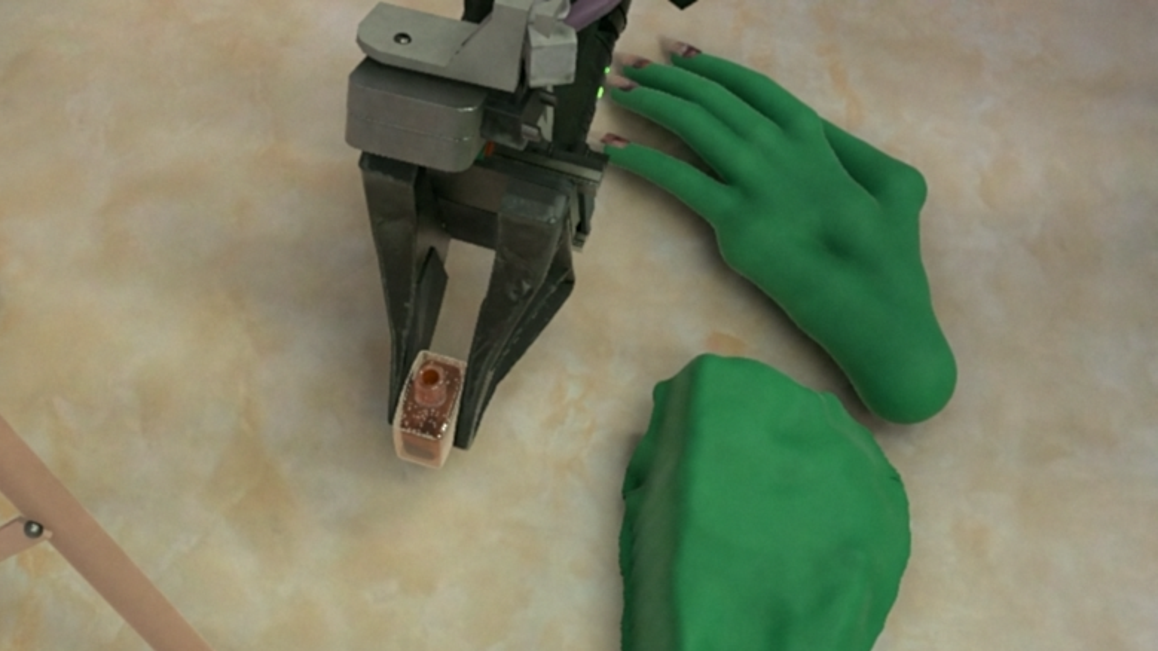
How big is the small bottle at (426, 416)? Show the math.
Real size ≈ 4.3 cm
Endpoints: (415, 461), (442, 355)
Size in pixels = √((442 − 415)² + (461 − 355)²) = 109 px
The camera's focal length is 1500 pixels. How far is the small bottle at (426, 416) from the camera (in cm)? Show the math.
Distance = focal length × real size ÷ size in pixels = 1500 × 4.3 ÷ 109 = 59.2 cm
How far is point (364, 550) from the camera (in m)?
0.599
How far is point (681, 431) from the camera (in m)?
0.558
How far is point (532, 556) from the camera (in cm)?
59.7
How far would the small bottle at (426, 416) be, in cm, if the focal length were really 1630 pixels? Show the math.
Distance = focal length × real size ÷ size in pixels = 1630 × 4.3 ÷ 109 = 64.3 cm
